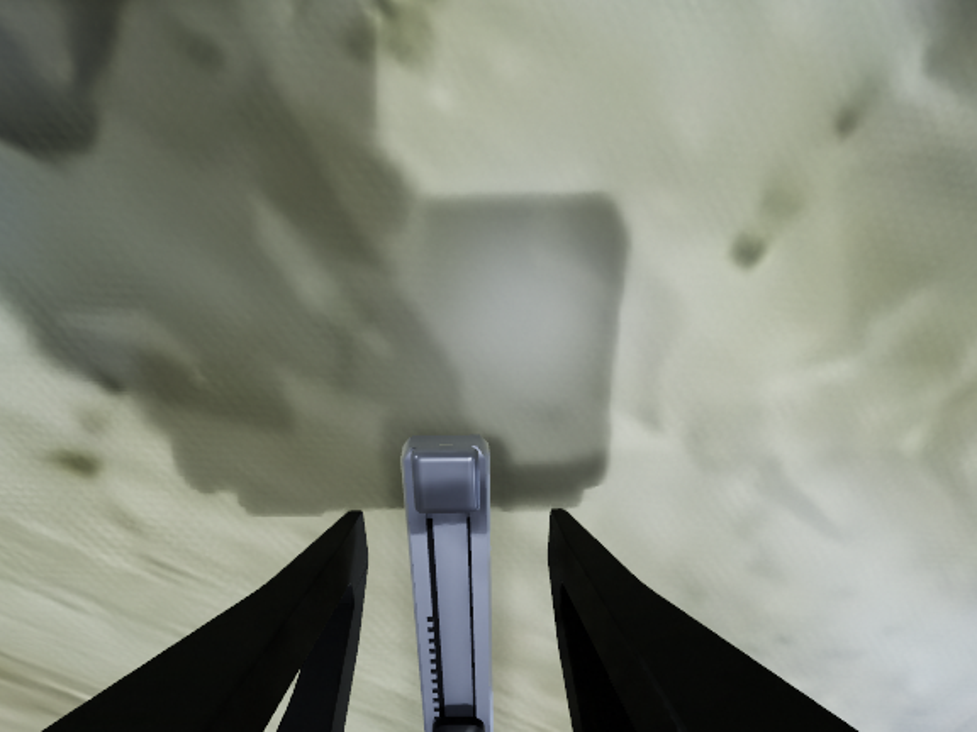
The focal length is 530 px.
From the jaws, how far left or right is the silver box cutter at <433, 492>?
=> 0.6 centimetres to the left
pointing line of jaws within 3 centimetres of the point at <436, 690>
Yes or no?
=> no
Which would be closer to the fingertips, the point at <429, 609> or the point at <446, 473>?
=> the point at <446, 473>
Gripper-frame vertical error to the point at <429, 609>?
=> 3.9 centimetres down
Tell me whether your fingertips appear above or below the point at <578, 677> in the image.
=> above
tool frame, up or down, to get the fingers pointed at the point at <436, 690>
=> down
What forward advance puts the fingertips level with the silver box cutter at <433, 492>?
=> 1.3 centimetres
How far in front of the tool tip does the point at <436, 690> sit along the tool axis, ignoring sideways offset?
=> 1.1 centimetres
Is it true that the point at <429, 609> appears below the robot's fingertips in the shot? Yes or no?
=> yes
